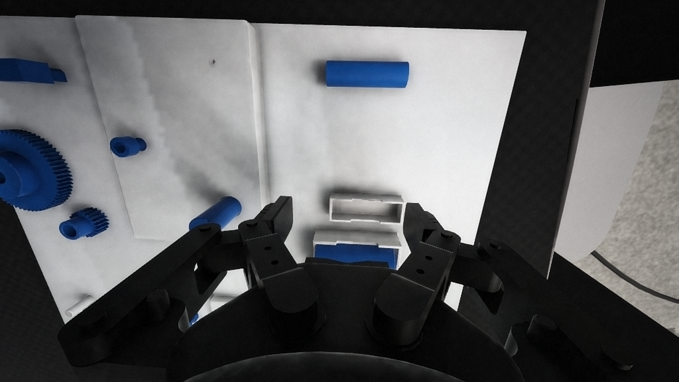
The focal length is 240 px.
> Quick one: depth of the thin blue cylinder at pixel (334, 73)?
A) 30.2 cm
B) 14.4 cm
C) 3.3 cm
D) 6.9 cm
B
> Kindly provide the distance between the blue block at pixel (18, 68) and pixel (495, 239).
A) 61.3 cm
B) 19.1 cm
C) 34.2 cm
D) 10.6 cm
C
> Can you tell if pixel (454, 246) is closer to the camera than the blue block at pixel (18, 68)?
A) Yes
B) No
A
